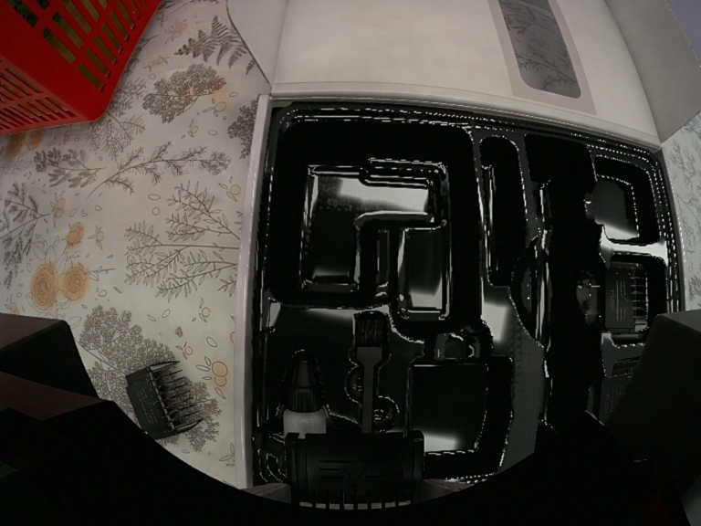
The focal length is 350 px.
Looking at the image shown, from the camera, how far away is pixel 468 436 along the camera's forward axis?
168 millimetres

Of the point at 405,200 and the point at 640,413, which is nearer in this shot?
the point at 640,413

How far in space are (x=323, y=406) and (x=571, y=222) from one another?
18.3cm

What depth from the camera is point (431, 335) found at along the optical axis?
0.537 ft

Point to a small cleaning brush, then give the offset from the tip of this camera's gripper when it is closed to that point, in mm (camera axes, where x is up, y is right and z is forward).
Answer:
[371,355], offset (34, 8, 50)

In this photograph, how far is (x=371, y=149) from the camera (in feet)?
0.642

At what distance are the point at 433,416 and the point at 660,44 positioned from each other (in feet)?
0.984

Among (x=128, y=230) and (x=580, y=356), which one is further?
(x=128, y=230)

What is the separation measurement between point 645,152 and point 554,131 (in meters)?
0.081

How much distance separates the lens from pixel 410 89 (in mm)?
165

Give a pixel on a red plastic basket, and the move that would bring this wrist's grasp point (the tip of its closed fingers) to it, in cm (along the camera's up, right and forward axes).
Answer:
(65, 77), offset (20.9, -20.5, 6.0)

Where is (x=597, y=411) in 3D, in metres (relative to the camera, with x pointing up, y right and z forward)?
(-0.089, 0.148, 0.160)

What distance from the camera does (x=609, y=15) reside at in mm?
182

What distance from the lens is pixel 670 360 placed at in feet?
0.071

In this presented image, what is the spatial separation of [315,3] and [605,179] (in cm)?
22.0

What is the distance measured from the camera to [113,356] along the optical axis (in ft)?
0.673

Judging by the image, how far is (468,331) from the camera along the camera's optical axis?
165mm

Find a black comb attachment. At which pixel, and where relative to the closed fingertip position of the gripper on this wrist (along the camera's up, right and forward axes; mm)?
(331, 467), offset (7, -8, -1)

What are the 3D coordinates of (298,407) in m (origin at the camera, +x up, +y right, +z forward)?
(-0.066, -0.023, 0.149)

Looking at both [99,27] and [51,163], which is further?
[51,163]
